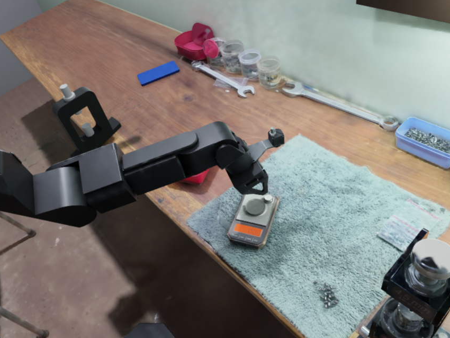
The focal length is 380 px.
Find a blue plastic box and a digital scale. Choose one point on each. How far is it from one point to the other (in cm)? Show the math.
Blue plastic box: pixel (447, 159), depth ≈ 83.7 cm
Digital scale: pixel (246, 224), depth ≈ 85.2 cm
Offset in the image plane ≈ 46.2 cm
Depth offset = 85.2 − 83.7 = 1.5 cm
Straight-line distance = √(offset in the image plane² + depth offset²) = √(46.2² + 1.5²) = 46.2 cm
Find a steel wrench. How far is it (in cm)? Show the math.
Pixel: (295, 92)
Opposite edges: (292, 88), (397, 126)
Apparent size = √((397 − 292)² + (126 − 88)²) = 112 px
Real size ≈ 31.5 cm
Depth = focal length × real size ÷ apparent size = 380 × 31.5 ÷ 112 = 106.9 cm
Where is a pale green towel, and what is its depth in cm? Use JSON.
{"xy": [344, 194], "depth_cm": 86.5}
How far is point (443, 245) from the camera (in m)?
0.388
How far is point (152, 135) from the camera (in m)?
1.174
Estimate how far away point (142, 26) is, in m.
1.719
